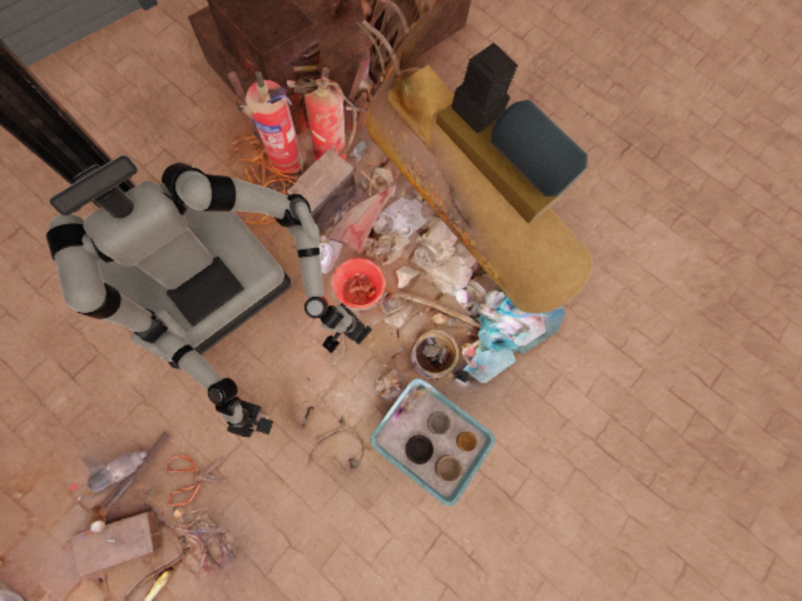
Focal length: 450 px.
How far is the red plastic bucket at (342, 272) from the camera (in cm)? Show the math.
Physical size ~ 19.0 cm
Edges: (330, 288), (384, 279)
Size in the image = sqrt((384 - 330)**2 + (288 - 279)**2) = 55 px
Depth = focal length * physical size / size in the image = 450 * 19.0 / 55 = 155.5 cm
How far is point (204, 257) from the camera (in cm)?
141.6
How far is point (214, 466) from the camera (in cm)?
149.4
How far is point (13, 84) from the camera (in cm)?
80.4
